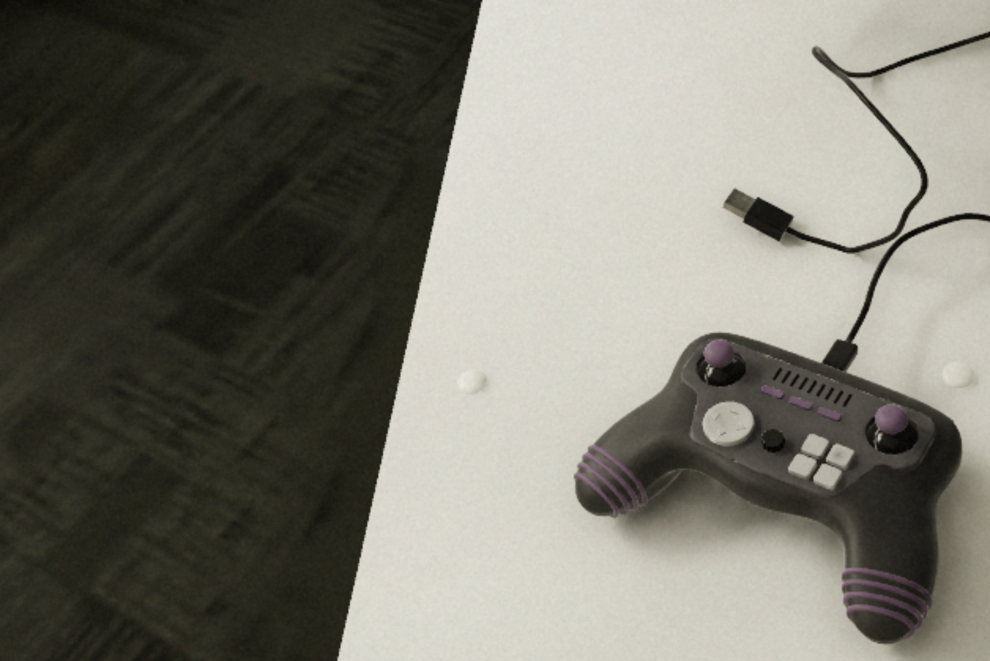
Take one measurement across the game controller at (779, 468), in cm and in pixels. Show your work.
True span ≈ 13.2 cm
Edges: (641, 405), (937, 540)
Span in pixels = √((937 - 641)² + (540 - 405)²) = 325 px
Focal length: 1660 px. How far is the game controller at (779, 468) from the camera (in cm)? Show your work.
Distance = focal length × true span / span in pixels = 1660 × 13.2 / 325 = 67.4 cm
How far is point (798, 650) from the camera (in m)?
0.651
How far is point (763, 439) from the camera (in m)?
0.667
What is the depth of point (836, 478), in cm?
64.9
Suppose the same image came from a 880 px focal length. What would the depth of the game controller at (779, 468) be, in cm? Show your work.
Distance = focal length × true span / span in pixels = 880 × 13.2 / 325 = 35.7 cm
